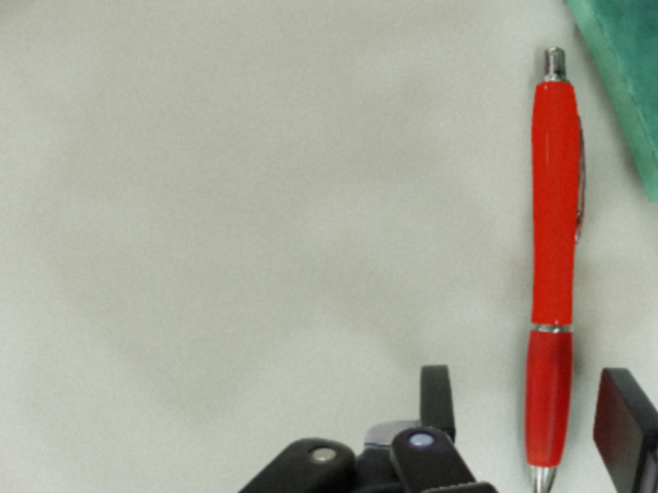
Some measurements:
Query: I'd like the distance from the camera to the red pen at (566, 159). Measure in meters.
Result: About 0.17 meters.
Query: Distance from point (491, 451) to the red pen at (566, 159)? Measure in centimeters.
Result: About 9 centimeters.
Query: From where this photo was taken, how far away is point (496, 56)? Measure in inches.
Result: About 7 inches.
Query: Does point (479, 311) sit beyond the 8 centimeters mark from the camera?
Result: Yes.
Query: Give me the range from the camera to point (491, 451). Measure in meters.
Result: About 0.18 meters.
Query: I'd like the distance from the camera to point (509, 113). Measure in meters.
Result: About 0.19 meters.
